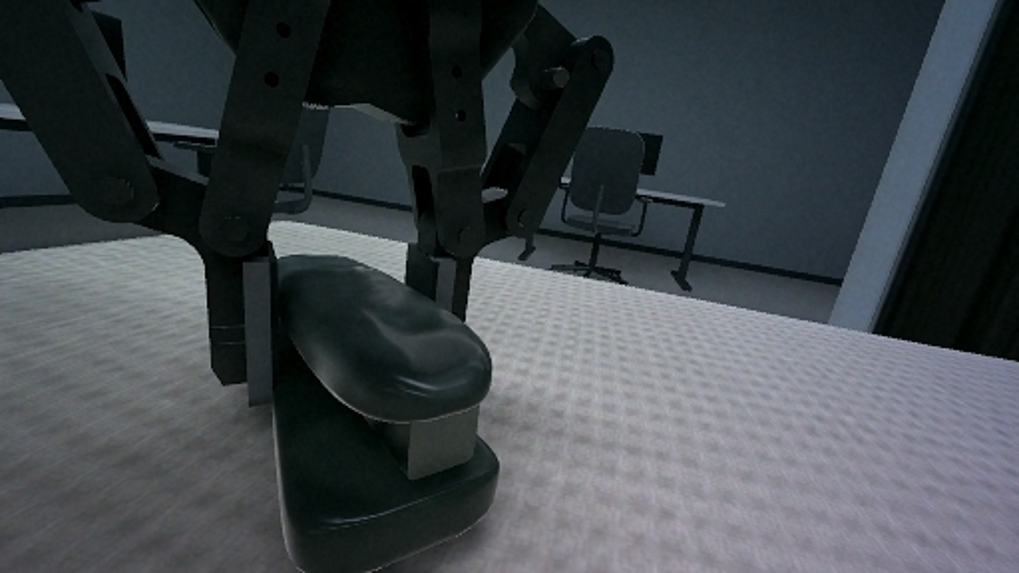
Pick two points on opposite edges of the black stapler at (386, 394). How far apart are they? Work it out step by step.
Actual size: about 6.6 cm
Opposite edges: (386, 274), (386, 564)
Size in pixels = 564 - 274 = 290 px
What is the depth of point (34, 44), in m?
0.07
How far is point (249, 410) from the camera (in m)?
0.12
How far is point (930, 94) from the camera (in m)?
0.61
